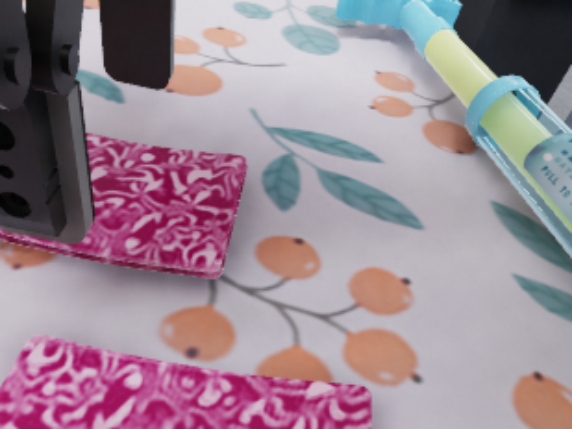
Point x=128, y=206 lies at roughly 167 millimetres from the camera.
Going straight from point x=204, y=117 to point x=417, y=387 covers 141 millimetres.
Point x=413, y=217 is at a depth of 200 millimetres.
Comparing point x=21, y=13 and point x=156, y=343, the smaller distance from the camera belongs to point x=21, y=13.
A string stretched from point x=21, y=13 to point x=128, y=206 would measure 92 millimetres.
